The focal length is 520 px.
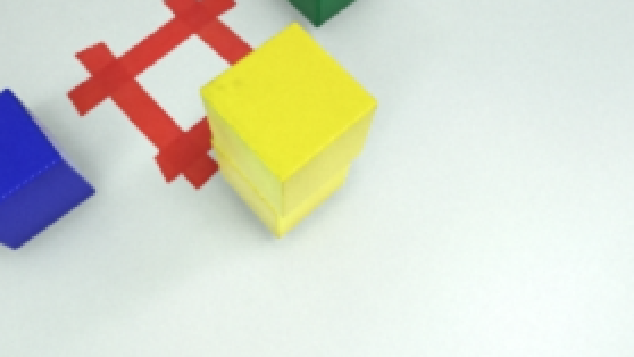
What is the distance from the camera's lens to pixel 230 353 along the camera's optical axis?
0.846 ft

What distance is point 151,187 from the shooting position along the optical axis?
28.5cm

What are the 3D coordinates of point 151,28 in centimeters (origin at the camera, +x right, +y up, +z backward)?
(-10.3, 9.3, -32.0)

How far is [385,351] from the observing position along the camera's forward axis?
0.861 feet

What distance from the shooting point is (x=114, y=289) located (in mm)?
265

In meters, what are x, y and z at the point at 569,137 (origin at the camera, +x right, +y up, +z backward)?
(0.149, 0.024, -0.310)

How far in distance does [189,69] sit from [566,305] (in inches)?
9.76

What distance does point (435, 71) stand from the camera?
1.052ft

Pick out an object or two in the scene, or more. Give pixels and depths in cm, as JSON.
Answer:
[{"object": "yellow block", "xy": [271, 101], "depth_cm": 19.6}]

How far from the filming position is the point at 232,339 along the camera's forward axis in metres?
0.26

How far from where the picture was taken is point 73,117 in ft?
0.97

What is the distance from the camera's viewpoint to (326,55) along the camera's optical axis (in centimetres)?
20.4
